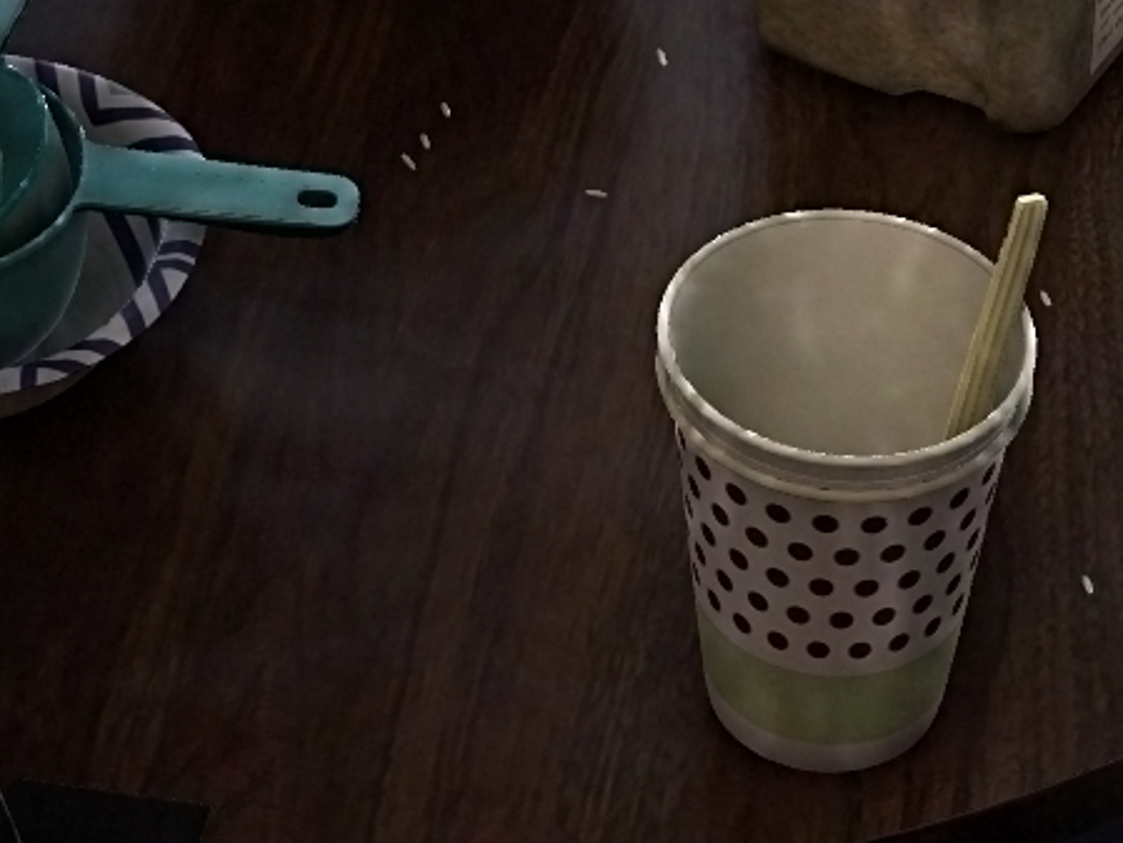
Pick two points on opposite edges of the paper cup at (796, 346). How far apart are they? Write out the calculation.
Physical size ≈ 8.9 cm
Edges: (660, 346), (1034, 346)
Size in the image = 1034 - 660 = 374 px
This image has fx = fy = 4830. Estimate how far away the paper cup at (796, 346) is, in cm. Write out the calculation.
Distance from the camera = focal length · physical size / size in the image = 4830 · 8.9 / 374 = 114.9 cm
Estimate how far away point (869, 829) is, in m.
1.186
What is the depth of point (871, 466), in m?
1.109
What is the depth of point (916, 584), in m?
1.151
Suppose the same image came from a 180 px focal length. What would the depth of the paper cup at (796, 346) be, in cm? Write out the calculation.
Distance from the camera = focal length · physical size / size in the image = 180 · 8.9 / 374 = 4.3 cm
